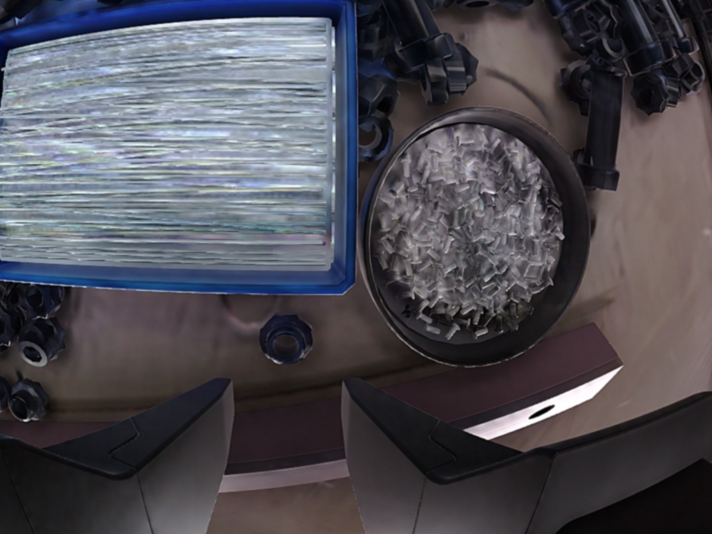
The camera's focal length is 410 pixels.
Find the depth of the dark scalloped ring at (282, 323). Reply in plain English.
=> Measured from the camera, the dark scalloped ring at (282, 323) is 5.2 inches away.
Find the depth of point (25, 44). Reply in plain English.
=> Measured from the camera, point (25, 44) is 3.1 inches away.
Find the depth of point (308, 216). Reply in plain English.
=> Measured from the camera, point (308, 216) is 3.8 inches away.
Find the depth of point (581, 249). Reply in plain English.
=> Measured from the camera, point (581, 249) is 5.4 inches away.
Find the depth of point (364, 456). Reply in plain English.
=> Measured from the camera, point (364, 456) is 2.8 inches away.
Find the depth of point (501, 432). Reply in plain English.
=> Measured from the camera, point (501, 432) is 6.1 inches away.
